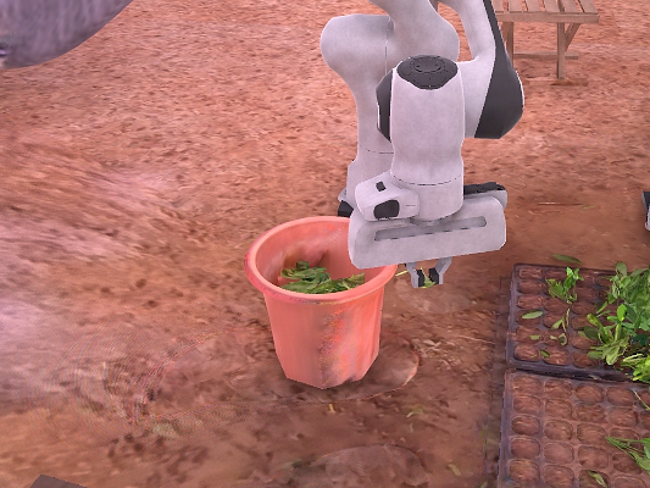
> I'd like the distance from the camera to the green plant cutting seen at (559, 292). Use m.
1.31 meters
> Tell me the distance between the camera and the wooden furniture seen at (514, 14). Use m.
2.11 meters
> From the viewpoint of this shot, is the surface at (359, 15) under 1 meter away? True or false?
False
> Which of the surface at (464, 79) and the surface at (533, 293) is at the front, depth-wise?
The surface at (464, 79)
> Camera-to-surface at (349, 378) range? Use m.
1.19 meters
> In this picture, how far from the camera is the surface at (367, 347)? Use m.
1.18 meters
